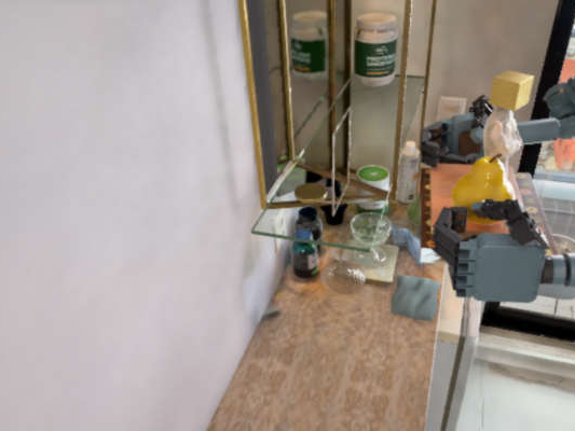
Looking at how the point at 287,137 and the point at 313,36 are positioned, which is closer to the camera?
the point at 287,137

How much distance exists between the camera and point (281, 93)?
108.8 centimetres

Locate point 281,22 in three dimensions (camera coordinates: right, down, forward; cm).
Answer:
(-1.3, -39.2, 102.6)

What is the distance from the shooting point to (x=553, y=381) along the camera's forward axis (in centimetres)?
208.9

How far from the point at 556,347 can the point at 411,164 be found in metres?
1.142

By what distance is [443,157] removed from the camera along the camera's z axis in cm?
104.4

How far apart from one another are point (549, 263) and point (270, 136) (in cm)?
60.4

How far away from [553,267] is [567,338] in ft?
5.503

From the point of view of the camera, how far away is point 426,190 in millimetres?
985

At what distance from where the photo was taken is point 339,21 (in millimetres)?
1467

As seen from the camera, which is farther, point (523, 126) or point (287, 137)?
point (287, 137)

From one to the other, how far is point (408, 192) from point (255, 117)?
0.821 metres

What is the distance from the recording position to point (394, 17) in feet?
4.797

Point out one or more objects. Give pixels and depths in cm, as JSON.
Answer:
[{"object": "grey blue cloth", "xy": [405, 303], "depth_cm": 129.5}, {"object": "gold disc", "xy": [311, 195], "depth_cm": 104.2}, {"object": "white statuette", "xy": [503, 94], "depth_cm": 81.4}, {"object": "big white tub", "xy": [374, 51], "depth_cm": 146.7}]

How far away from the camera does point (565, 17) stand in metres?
1.464

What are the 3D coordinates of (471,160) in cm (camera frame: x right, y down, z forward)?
(37.1, -11.2, 102.1)

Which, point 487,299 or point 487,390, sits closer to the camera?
point 487,299

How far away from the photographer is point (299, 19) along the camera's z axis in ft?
3.713
